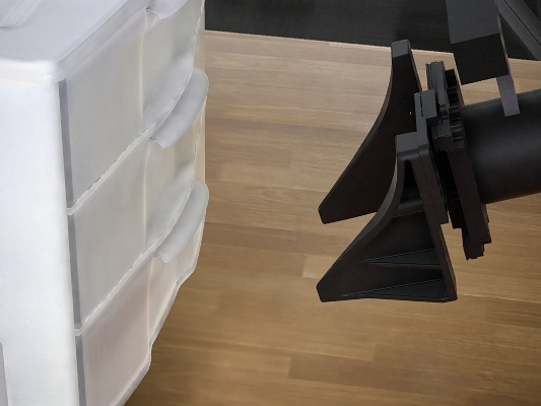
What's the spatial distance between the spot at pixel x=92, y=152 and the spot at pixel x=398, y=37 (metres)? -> 2.114 m
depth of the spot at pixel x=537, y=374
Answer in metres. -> 1.030 m
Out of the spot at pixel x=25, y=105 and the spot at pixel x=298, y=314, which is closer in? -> The spot at pixel x=25, y=105
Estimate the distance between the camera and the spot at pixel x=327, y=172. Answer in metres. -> 1.222 m
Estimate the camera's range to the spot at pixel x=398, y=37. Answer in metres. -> 2.873 m
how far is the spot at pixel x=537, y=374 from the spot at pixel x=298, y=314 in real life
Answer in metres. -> 0.166 m
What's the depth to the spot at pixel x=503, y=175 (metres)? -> 0.859 m
